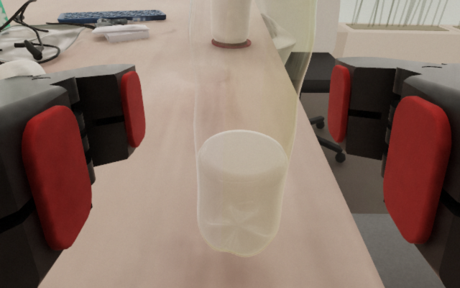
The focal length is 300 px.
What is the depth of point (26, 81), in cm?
9.9
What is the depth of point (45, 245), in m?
0.071
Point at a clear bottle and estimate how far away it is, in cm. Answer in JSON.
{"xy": [242, 120], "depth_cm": 14.8}
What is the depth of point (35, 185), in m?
0.066
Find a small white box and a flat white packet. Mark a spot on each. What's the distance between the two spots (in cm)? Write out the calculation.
Small white box: pixel (120, 38), depth ≈ 65.5 cm
Flat white packet: pixel (130, 29), depth ≈ 67.3 cm
Offset in the image plane ≈ 3.1 cm
Depth offset = 67.3 - 65.5 = 1.8 cm
Straight-line distance = sqrt(offset in the image plane^2 + depth offset^2) = sqrt(3.1^2 + 1.8^2) = 3.6 cm
